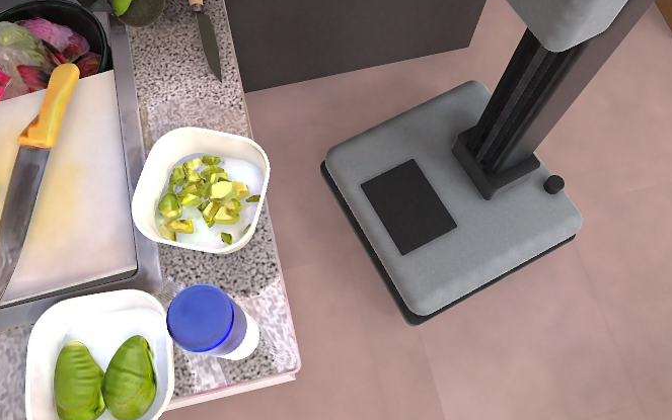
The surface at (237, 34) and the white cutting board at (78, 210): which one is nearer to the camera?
white cutting board at (78, 210)
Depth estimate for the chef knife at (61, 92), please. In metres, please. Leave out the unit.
0.632
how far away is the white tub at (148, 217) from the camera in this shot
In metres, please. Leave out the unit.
0.565
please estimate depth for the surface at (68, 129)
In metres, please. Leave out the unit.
0.638
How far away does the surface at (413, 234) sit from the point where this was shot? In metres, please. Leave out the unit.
1.221
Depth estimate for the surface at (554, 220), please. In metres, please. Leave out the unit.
1.242
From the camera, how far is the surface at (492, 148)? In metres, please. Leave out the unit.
1.137
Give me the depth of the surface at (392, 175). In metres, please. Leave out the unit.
1.271
